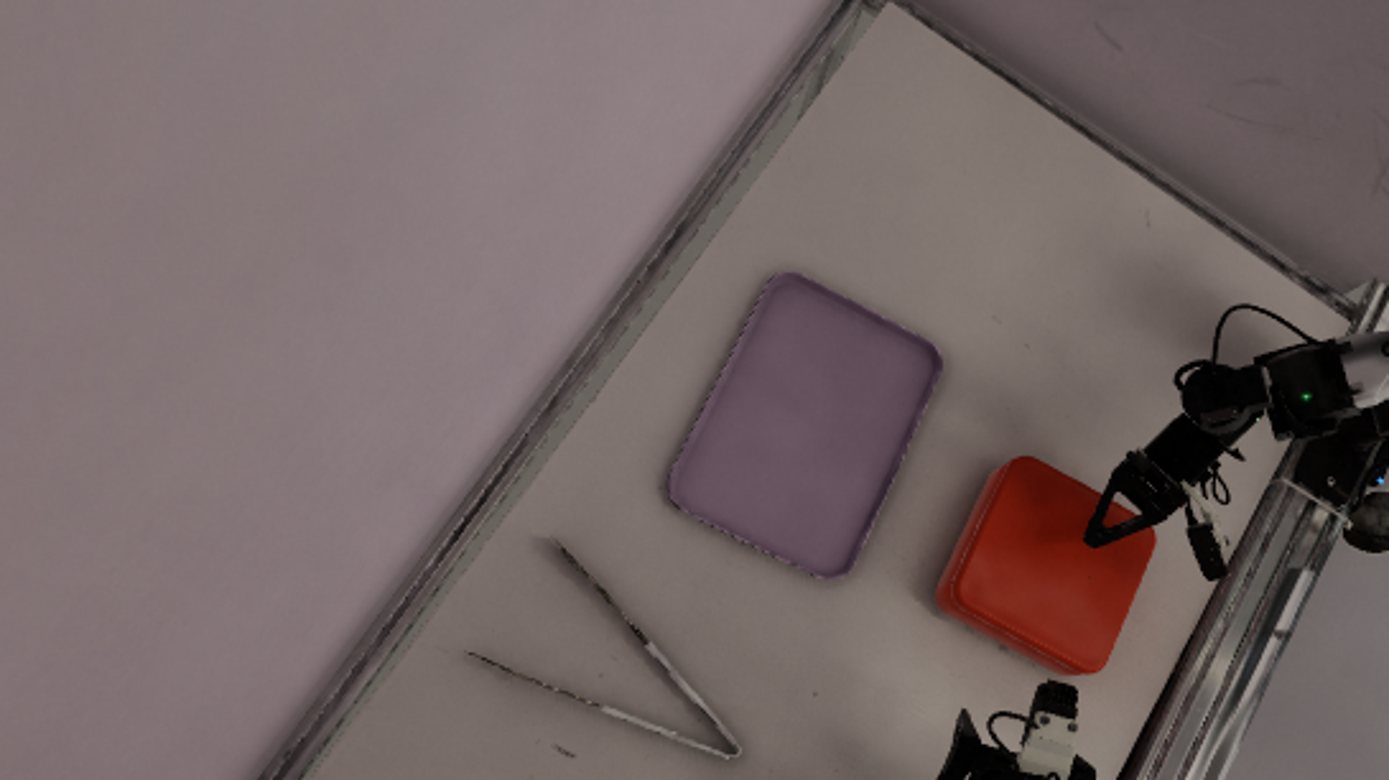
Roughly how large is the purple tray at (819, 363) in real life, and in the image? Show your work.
True span ≈ 30.5 cm
Opposite edges: (749, 544), (867, 308)
Apparent span = √((867 - 749)² + (544 - 308)²) = 264 px
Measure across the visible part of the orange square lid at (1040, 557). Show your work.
True span ≈ 18.6 cm
Opposite edges: (976, 525), (1131, 602)
Apparent span = √((1131 - 976)² + (602 - 525)²) = 173 px
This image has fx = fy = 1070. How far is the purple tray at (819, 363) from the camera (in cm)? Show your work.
Distance from the camera = focal length × true span / apparent span = 1070 × 30.5 / 264 = 123.6 cm
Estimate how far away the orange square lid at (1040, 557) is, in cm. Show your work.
Distance from the camera = focal length × true span / apparent span = 1070 × 18.6 / 173 = 115.0 cm
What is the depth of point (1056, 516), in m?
1.14
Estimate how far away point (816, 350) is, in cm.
120.0
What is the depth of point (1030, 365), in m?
1.25
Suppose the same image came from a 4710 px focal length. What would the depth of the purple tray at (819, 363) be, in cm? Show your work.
Distance from the camera = focal length × true span / apparent span = 4710 × 30.5 / 264 = 544.1 cm
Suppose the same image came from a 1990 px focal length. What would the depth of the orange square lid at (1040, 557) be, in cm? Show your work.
Distance from the camera = focal length × true span / apparent span = 1990 × 18.6 / 173 = 214.0 cm
